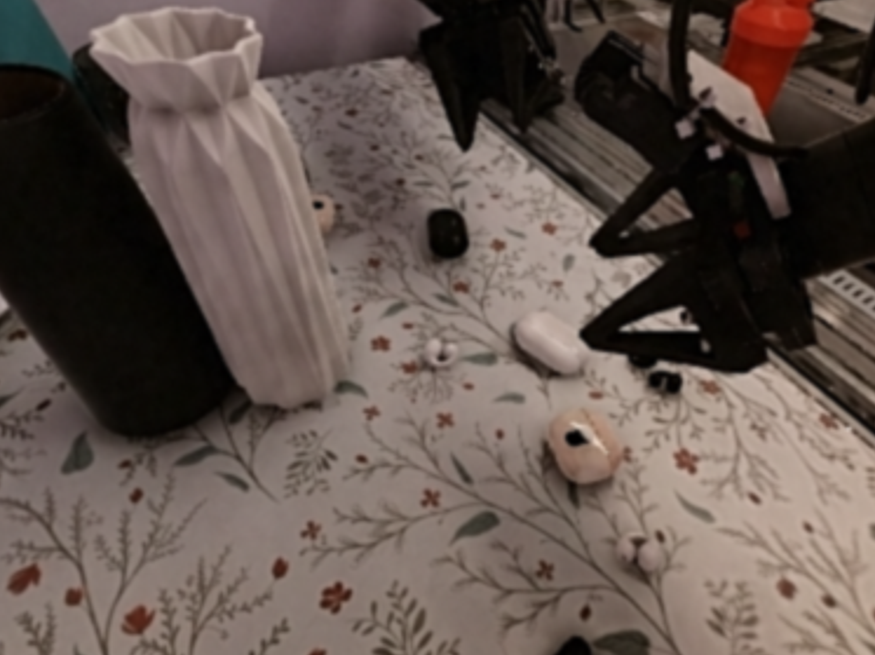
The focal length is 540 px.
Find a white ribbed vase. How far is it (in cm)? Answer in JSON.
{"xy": [226, 153], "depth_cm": 25.9}
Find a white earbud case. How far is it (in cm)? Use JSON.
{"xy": [566, 353], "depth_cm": 42.4}
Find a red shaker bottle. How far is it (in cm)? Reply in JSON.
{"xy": [761, 48], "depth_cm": 66.2}
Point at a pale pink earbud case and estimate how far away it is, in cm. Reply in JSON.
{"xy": [573, 437], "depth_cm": 37.2}
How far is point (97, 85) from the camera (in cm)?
56.5
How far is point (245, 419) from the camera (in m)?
0.390
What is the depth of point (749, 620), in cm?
32.2
